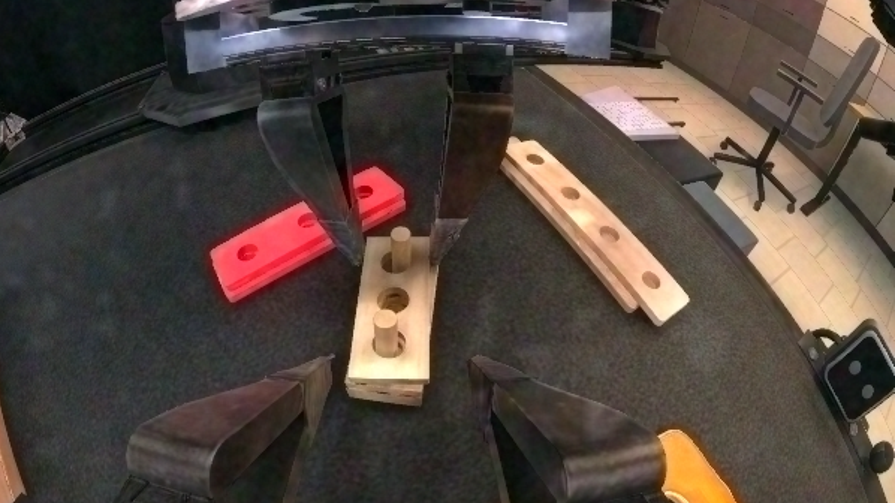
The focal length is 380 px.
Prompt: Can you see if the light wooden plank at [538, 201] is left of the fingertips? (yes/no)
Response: No

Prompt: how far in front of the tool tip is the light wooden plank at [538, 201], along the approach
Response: Something like 10.2 centimeters.

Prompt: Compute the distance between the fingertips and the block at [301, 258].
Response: 8.4 centimeters.

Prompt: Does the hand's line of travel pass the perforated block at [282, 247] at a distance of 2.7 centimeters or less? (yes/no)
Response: No

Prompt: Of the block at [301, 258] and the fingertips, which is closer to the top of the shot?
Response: The block at [301, 258] is nearer the top of the shot than the fingertips.

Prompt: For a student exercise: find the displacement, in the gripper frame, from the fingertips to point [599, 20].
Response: It needs 6.6 centimeters to the right, 11.9 centimeters up and 0.7 centimeters forward.

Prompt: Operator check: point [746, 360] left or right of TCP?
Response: Right!

